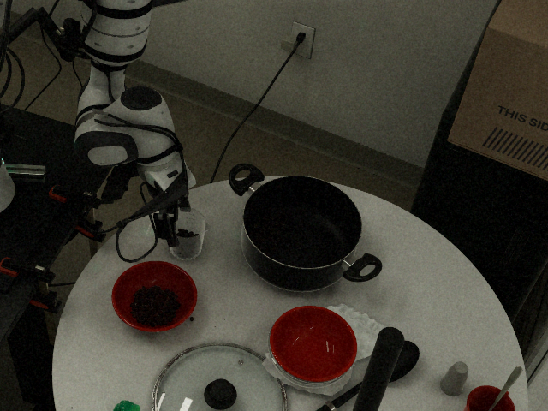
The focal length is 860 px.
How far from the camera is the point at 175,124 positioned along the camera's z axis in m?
3.032

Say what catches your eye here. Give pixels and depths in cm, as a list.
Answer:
- measuring cup [188,245]: 173.0 cm
- pot [324,208]: 187.2 cm
- empty red bowl [301,347]: 165.3 cm
- gray shaker [456,378]: 159.6 cm

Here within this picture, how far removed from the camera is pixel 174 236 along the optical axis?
168.8 centimetres

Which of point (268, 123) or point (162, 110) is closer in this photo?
point (162, 110)

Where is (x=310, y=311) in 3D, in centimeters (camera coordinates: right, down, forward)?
(7.0, 20.3, 165.6)

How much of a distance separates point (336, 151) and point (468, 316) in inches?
51.45

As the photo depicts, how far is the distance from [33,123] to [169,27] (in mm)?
1145

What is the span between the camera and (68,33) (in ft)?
4.622

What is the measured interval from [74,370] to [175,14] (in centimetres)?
158.6

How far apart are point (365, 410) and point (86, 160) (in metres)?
0.785

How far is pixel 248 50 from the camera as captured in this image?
2841 millimetres

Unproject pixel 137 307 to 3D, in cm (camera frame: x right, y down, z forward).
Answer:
(-26.8, 20.1, 168.1)

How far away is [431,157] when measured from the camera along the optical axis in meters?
1.983

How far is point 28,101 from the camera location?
303.7cm

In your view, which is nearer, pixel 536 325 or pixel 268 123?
pixel 536 325

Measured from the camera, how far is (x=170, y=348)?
5.387 ft

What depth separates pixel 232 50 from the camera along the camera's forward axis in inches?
112.96

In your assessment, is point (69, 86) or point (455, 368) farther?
point (69, 86)
